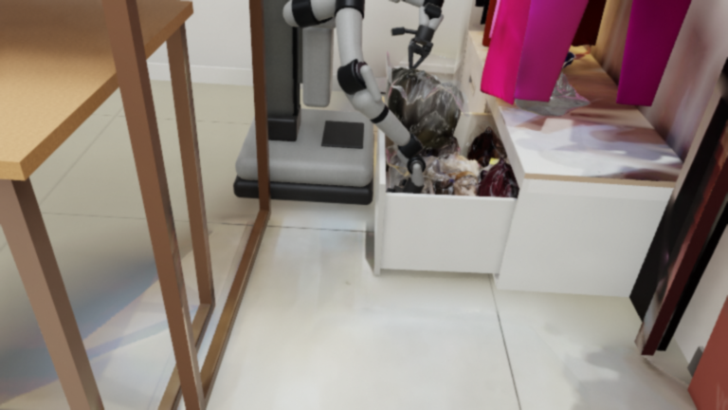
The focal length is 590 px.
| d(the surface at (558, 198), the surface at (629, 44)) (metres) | 0.5 |
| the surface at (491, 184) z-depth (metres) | 1.8 |
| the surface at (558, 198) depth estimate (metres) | 1.6 |
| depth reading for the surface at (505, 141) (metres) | 1.8 |
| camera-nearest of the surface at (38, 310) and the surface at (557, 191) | surface at (38, 310) |
